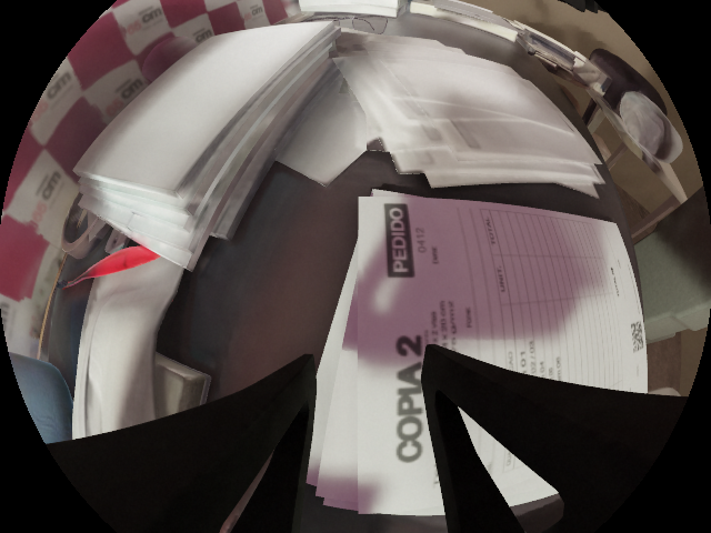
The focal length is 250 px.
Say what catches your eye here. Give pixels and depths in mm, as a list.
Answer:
- white sheet (313, 149): 132 mm

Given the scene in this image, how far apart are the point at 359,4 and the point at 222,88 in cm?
44.2

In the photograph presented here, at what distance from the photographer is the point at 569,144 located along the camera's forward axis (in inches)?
5.65

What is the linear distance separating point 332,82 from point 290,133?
0.254 ft

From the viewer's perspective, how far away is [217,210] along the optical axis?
107 mm

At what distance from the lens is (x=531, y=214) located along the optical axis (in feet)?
0.36

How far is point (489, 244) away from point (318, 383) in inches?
3.72

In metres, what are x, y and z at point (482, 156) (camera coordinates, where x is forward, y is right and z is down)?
(0.123, 0.076, -0.066)

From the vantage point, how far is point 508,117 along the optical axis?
0.14 m

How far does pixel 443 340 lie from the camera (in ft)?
0.28

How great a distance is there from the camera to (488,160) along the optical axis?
0.405ft

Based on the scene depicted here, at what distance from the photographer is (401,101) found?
0.14 m

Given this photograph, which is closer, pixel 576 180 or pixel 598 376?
pixel 598 376

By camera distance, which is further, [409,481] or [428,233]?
[428,233]

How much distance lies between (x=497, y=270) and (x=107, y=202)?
22.4cm

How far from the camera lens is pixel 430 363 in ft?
0.21

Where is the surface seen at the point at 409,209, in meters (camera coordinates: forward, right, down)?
(0.108, 0.025, -0.026)

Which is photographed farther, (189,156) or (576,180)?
(576,180)
